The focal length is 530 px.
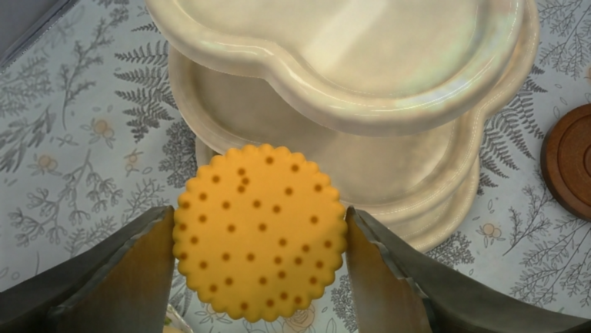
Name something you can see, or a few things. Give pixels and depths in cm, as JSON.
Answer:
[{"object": "round scalloped sweet", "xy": [272, 215], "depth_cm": 14.3}]

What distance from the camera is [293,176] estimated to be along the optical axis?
145mm

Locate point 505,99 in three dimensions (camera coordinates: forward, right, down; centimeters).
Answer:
(33.2, 13.2, -4.2)

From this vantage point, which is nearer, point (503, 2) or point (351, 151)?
point (503, 2)

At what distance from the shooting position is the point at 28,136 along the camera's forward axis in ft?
1.589

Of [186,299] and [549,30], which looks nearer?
[186,299]

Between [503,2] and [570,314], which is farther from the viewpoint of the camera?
[570,314]

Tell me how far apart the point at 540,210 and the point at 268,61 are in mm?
347

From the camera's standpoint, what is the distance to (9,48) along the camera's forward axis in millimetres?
512

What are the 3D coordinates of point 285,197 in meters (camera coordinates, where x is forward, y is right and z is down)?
(0.144, -0.003, 0.008)

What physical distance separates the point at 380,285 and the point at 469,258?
38.1 centimetres

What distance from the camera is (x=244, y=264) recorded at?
0.141 meters

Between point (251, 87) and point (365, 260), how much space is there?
251 mm

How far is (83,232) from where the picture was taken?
46.6cm

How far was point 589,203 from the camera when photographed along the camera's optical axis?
1.513 ft

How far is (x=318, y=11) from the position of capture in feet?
0.799

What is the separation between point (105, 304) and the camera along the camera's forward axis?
0.302ft

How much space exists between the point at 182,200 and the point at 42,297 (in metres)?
0.066
